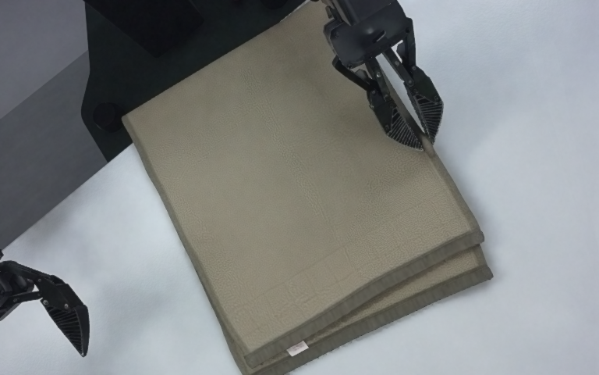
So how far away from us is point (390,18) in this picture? 0.565 metres.
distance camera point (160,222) 0.754 metres.
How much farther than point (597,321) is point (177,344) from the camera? 0.096 metres.
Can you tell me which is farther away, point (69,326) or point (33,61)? Point (33,61).
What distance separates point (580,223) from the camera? 0.647 metres.
